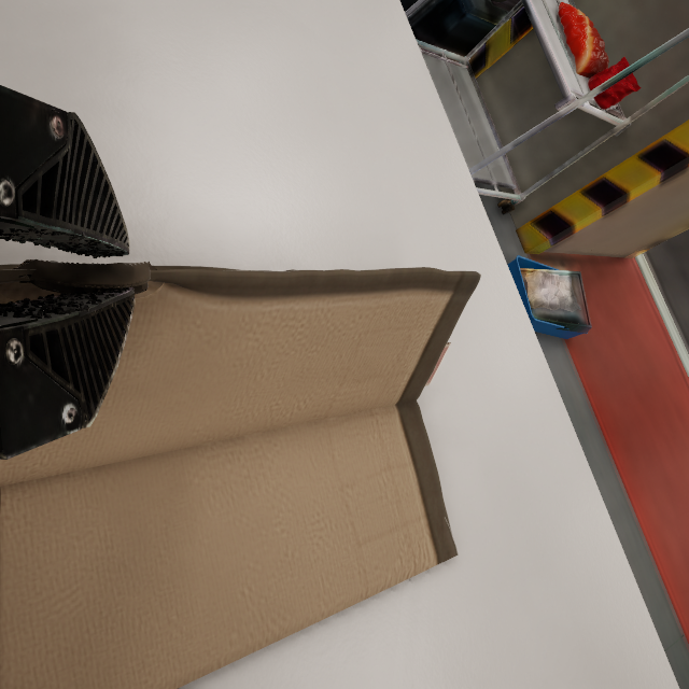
range delta point (347, 51) minus point (378, 376) (centimetres): 15.1
sensor-to-rack near (545, 18) distance (centimetres): 179.5
depth reading for point (230, 341) (centimetres): 25.2
proximity winner point (264, 248) vs point (263, 570): point (263, 570)
camera range to point (272, 608) (centimetres): 27.6
